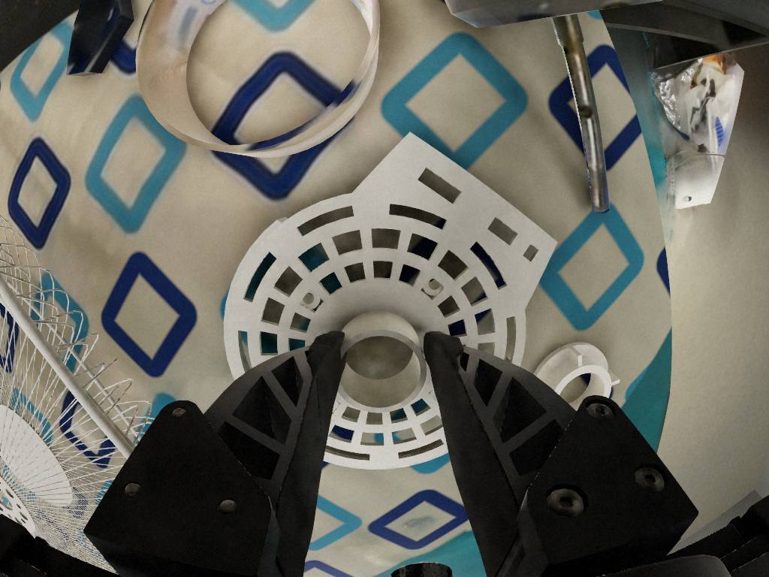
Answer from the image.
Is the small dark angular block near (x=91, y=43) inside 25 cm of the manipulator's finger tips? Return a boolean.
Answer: true
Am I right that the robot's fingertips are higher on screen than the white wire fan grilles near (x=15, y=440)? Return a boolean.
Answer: True.
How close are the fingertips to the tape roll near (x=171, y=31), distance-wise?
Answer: Around 14.1 cm, I'd say.
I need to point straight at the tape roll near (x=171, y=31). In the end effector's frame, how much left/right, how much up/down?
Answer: Move 7.5 cm to the left and 11.7 cm up.
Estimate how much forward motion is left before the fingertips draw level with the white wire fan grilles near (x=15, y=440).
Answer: Around 1.9 cm to go.
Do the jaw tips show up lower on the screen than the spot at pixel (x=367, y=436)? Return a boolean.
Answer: False.
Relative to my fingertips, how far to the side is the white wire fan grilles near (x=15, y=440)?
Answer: Estimate: 27.7 cm to the left.
